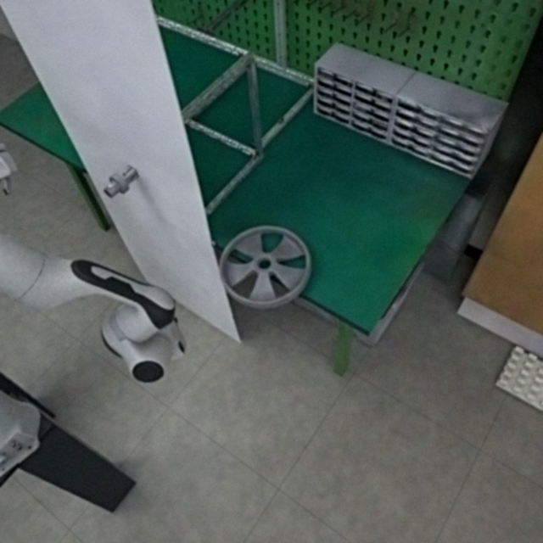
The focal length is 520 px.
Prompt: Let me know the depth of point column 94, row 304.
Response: 2.62 meters

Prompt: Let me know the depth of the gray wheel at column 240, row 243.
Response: 1.71 meters

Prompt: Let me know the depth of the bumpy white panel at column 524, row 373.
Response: 2.26 meters

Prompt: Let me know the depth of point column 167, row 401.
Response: 2.32 meters

